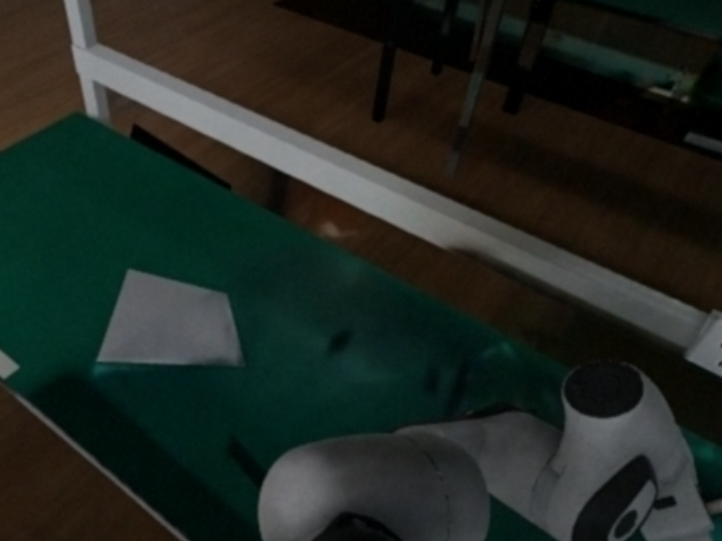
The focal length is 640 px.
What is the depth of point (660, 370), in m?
1.877
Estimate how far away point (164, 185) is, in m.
1.265
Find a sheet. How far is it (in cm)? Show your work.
Location: (135, 323)
Edges: (112, 315), (234, 320)
Apparent size = √((234 - 112)² + (320 - 315)²) = 122 px
Physical size ≈ 19.4 cm
Depth = focal length · physical size / apparent size = 640 · 19.4 / 122 = 101.8 cm
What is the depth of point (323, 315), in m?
1.040
